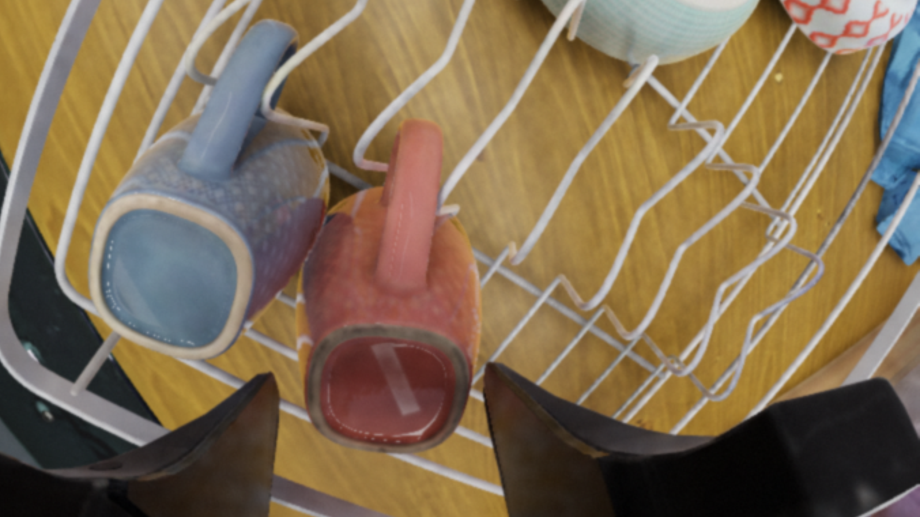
Q: Which one is closer to the fingertips here, the white wire dish rack at pixel 633,78 or the orange-red mug at pixel 415,272?
A: the orange-red mug
Q: Sideways, where's the point at 169,378 compared to the fingertips? I need it in cm.
A: 12.0 cm to the left
Q: What's the distance from my viewpoint to the point at 169,378? I need it in cm.
A: about 26.2 cm
Q: how far is the point at 2,395 away from the gripper tips
I need it in cm.
A: about 28.5 cm
